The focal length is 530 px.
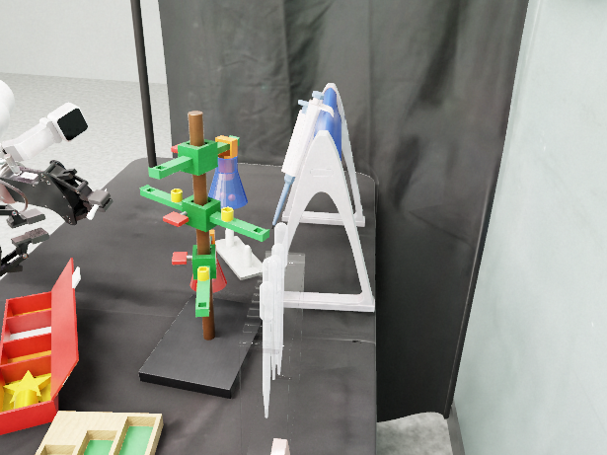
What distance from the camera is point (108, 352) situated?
70.9 centimetres

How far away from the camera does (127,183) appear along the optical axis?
1.190 metres

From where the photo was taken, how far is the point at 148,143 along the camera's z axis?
1.209 m

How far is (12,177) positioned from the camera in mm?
663

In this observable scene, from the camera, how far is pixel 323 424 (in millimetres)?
616

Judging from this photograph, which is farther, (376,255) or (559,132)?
(376,255)

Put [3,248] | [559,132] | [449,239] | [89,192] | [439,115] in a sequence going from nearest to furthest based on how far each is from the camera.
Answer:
[89,192]
[559,132]
[439,115]
[449,239]
[3,248]

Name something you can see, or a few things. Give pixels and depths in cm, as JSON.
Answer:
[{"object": "red box", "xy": [37, 329], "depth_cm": 74.0}, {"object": "green block", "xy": [201, 273], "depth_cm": 61.0}]

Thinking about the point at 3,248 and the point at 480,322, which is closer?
the point at 480,322

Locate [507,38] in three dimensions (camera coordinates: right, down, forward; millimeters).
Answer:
(402, -371, 1038)

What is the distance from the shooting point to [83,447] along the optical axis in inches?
22.28

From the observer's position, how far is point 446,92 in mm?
1142

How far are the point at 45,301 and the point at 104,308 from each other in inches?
3.19

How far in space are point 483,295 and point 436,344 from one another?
23.2 cm

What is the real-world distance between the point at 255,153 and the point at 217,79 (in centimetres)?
19.5

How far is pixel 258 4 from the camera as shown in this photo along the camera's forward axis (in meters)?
1.111

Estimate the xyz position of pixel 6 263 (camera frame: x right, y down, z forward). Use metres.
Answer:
(-0.317, 0.038, 0.567)

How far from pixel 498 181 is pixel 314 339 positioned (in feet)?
2.253
